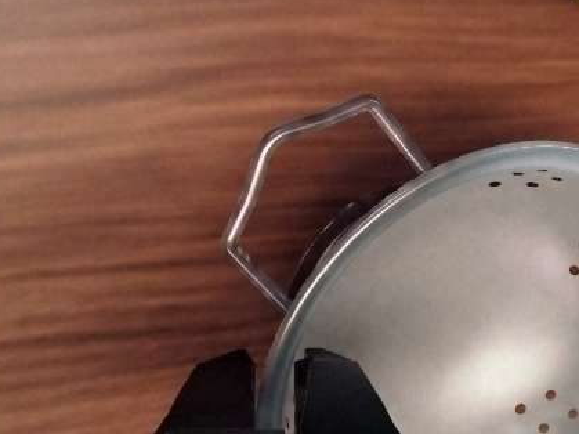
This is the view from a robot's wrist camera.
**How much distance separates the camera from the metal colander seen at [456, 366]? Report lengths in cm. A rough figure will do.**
It's about 21 centimeters away.

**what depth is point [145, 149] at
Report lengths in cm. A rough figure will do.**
18 centimeters from the camera.

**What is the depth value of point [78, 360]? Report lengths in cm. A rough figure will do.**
Depth: 19 centimeters.

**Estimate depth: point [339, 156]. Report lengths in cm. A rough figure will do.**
Somewhere near 20 centimeters.

